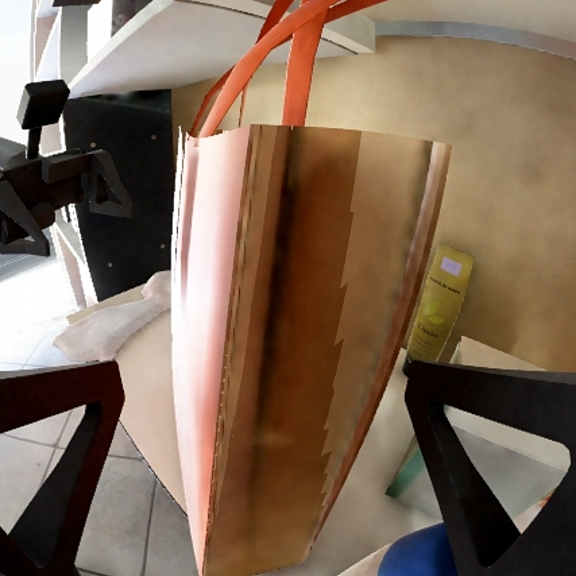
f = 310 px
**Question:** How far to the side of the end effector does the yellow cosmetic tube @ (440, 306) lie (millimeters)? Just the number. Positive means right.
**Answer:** 161

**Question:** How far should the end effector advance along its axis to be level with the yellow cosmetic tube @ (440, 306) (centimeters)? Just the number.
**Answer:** 16.3

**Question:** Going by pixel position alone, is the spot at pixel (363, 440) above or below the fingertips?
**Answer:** below

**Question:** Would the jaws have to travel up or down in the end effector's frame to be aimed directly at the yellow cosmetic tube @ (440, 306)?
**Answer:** down

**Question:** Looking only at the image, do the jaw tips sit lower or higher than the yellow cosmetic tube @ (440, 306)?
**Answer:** lower

